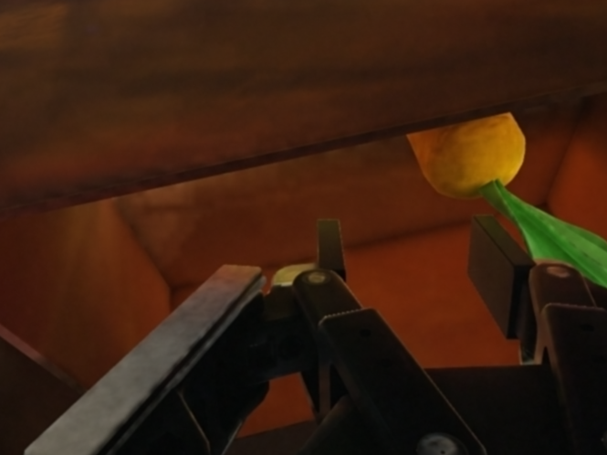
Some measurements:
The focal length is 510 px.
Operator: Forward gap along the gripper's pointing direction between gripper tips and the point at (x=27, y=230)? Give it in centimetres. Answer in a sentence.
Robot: The point at (x=27, y=230) lies ahead of the gripper tips, along the gripper axis, by 2.5 cm.
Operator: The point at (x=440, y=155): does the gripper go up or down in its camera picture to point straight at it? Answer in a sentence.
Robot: In the camera picture, the jaws need to travel toward the point at (x=440, y=155) by going up.
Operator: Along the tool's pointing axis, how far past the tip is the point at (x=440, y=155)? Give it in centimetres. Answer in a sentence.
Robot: Depth-wise, along the approach, the point at (x=440, y=155) lies in front of the fingers by 0.8 cm.
